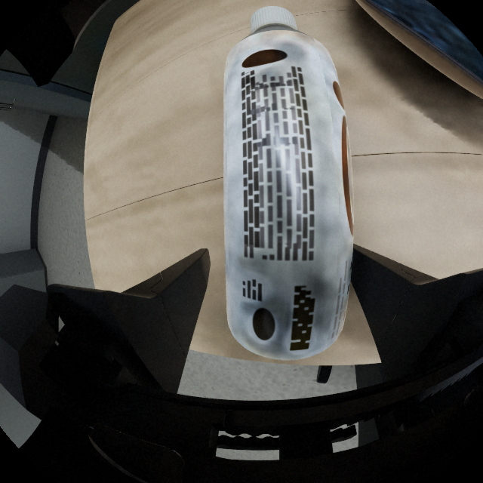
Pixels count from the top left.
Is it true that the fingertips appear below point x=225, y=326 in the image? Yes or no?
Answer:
No.
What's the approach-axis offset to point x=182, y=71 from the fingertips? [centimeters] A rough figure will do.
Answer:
11 cm.
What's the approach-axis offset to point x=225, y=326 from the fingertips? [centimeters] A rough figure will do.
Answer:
2 cm.
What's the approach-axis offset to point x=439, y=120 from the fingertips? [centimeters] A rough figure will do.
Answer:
2 cm.
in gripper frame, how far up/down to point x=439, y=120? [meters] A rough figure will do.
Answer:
Up by 0.10 m.
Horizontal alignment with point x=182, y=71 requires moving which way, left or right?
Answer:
Left.
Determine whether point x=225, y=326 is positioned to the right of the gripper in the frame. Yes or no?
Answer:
No.
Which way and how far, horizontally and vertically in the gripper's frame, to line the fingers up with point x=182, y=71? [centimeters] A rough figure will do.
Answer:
Left by 9 cm, then up by 14 cm.
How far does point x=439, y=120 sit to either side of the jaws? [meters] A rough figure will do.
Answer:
Right by 0.12 m.
